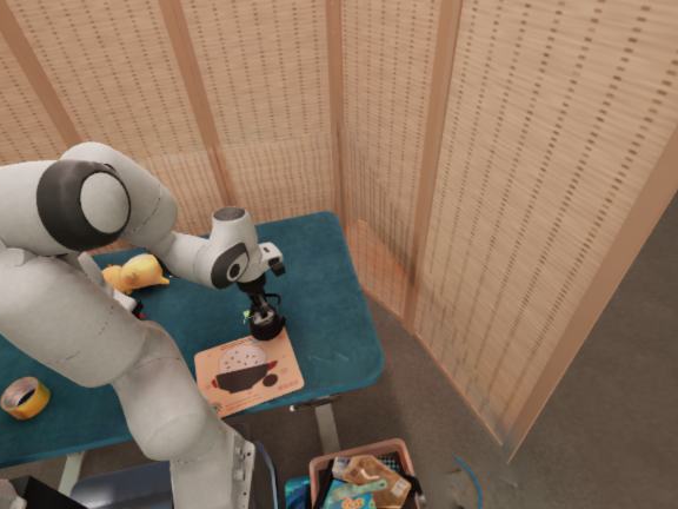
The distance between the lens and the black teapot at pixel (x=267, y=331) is 41.4 inches.
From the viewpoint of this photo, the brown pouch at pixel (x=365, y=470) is 46.9 inches away.
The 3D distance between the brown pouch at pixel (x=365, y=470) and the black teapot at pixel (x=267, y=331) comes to 21.2 inches.
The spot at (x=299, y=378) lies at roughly 39.2 inches from the camera.
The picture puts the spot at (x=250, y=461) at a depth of 33.1 inches.
